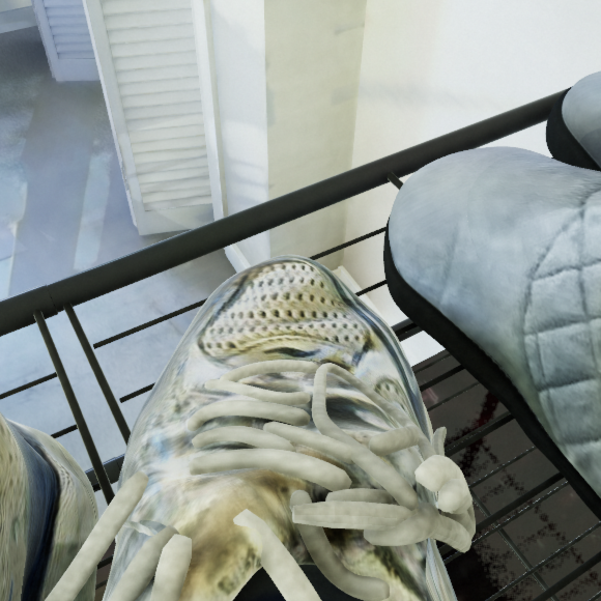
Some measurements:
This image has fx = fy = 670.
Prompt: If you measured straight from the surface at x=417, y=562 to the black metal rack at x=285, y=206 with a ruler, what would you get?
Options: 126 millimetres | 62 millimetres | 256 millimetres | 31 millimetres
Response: 256 millimetres

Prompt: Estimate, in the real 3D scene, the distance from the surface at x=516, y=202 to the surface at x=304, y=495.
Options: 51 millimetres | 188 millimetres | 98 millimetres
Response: 188 millimetres

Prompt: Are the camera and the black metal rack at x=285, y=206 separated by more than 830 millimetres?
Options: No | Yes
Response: No

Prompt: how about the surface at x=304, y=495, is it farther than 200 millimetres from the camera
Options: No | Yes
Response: No

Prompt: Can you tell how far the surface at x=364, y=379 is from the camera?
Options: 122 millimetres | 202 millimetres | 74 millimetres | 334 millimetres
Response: 202 millimetres

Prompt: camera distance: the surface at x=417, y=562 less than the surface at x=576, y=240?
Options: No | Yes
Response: Yes

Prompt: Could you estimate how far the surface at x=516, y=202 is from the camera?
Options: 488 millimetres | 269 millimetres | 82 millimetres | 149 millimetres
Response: 269 millimetres

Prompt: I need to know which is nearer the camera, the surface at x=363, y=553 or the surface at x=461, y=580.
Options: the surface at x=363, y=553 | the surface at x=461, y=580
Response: the surface at x=363, y=553

